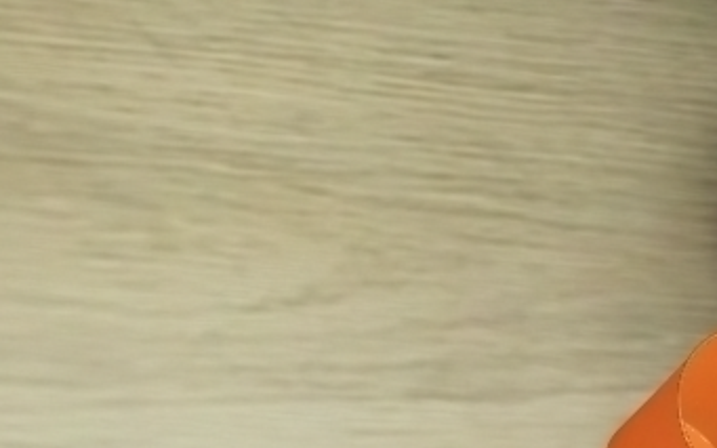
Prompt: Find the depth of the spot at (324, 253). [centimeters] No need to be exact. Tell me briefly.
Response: Somewhere near 32cm.

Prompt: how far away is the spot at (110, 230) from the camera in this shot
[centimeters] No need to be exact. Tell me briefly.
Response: I'd estimate 32cm.

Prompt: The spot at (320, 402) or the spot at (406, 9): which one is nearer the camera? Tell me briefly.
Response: The spot at (320, 402).

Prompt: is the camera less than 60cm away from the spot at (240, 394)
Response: yep

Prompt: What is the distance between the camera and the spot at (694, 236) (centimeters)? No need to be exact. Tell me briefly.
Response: I'd estimate 35cm.

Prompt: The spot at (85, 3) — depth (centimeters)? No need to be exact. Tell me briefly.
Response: Maybe 34cm.

